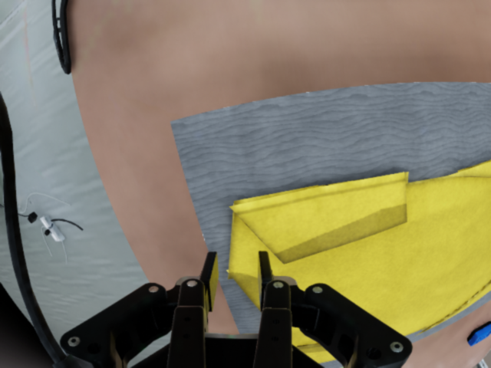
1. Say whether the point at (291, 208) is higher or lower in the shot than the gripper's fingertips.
higher
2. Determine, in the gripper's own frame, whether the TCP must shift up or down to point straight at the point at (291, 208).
up
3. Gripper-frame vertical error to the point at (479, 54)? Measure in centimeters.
up by 22.9
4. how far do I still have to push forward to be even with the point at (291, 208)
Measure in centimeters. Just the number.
1.7
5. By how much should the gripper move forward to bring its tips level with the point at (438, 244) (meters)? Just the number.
0.024
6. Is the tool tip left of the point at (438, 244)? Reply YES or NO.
YES
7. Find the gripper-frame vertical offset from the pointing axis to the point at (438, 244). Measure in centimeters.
down by 1.3
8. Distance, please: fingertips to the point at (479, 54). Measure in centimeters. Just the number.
42.4
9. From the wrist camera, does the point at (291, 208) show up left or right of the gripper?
right
